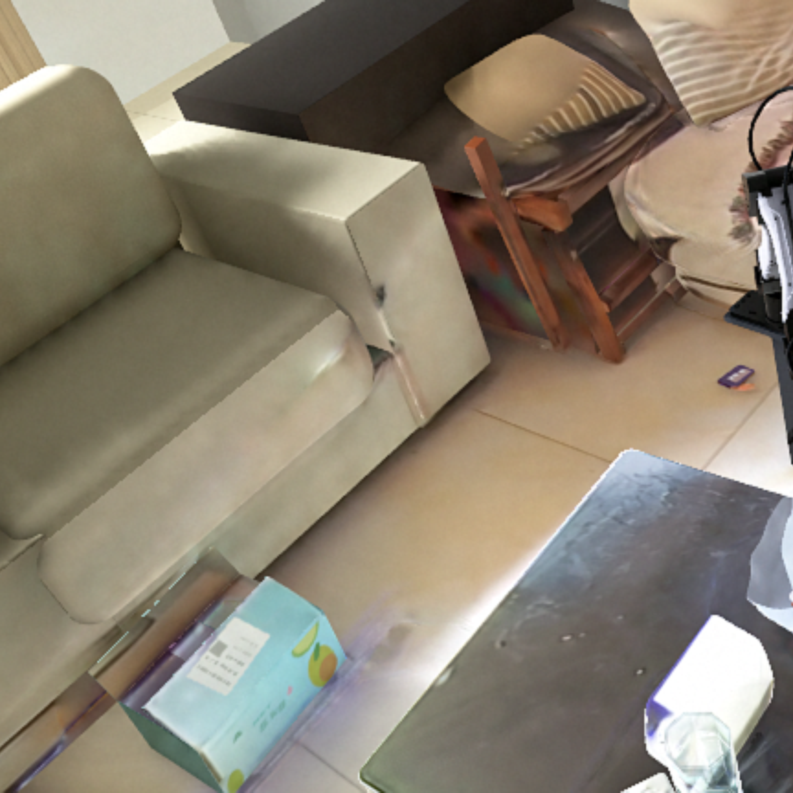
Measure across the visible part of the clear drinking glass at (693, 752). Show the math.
Real span ~ 6.5 cm
Edges: (664, 752), (733, 752)
Span in pixels = 733 - 664 = 69 px
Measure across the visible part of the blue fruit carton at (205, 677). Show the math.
Real span ~ 35.4 cm
Edges: (150, 745), (283, 585)
Span in pixels = sqrt((283 - 150)**2 + (745 - 585)**2) = 208 px
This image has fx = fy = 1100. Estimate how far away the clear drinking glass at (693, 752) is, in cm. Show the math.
Distance = focal length * real span / span in pixels = 1100 * 6.5 / 69 = 103.6 cm
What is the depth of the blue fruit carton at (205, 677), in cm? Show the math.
Distance = focal length * real span / span in pixels = 1100 * 35.4 / 208 = 187.2 cm
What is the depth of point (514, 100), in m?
2.441
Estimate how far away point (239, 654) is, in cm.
184.8
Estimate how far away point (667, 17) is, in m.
2.456
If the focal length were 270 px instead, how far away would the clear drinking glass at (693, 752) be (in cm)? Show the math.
Distance = focal length * real span / span in pixels = 270 * 6.5 / 69 = 25.4 cm
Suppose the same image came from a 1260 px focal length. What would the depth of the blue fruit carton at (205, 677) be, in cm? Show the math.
Distance = focal length * real span / span in pixels = 1260 * 35.4 / 208 = 214.4 cm
